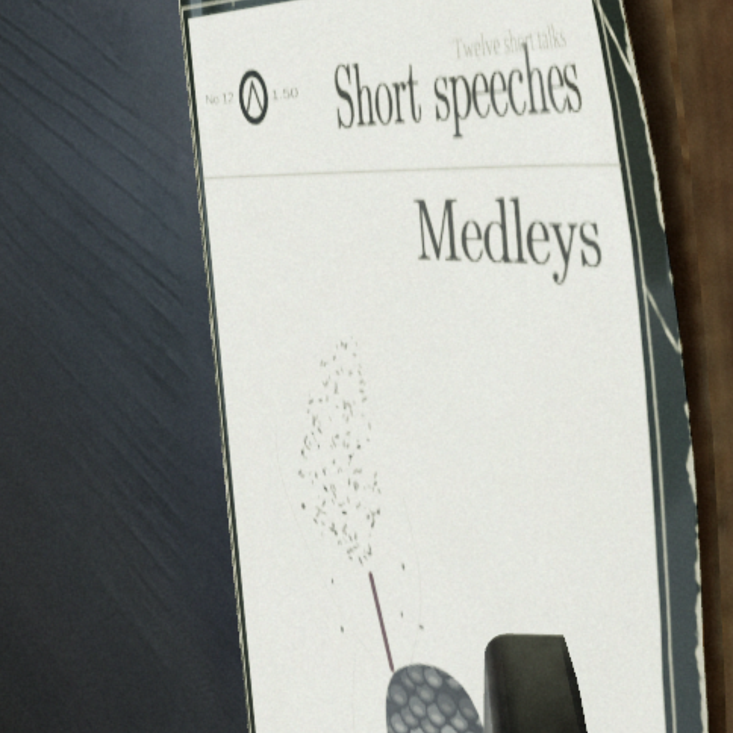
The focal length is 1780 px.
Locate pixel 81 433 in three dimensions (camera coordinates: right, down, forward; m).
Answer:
(-0.066, 0.016, 0.413)

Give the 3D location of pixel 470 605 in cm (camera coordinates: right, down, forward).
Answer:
(1.4, 3.2, 23.6)

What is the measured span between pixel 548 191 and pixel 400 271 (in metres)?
0.034

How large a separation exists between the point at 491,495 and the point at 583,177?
0.047 m

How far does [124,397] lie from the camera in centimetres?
39.4

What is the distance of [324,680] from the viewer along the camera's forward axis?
0.882 feet

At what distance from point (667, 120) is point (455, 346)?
0.161 feet

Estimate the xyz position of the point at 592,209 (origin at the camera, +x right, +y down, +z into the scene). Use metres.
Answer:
(0.026, -0.018, 0.204)

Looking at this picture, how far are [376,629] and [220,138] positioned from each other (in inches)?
3.05

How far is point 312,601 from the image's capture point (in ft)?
0.880

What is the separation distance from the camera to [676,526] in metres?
0.201

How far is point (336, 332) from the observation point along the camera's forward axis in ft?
0.831

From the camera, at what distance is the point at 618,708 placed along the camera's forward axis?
0.701 ft

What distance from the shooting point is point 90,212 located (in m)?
0.394

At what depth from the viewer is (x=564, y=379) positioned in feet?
0.701

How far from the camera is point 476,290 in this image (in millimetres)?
226

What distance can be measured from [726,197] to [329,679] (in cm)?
10.7
